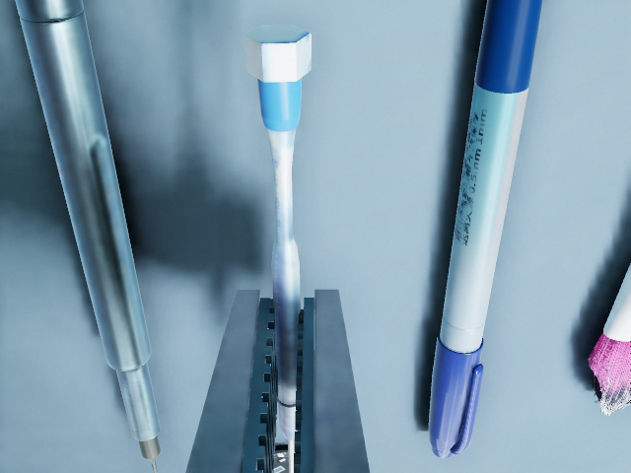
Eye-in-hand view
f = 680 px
- the blue cylinder located at x=455, y=383 camera depth: 16.5 cm
- measured depth of the grey precision screwdriver located at x=106, y=252: 14.3 cm
- estimated depth of point x=311, y=324: 12.3 cm
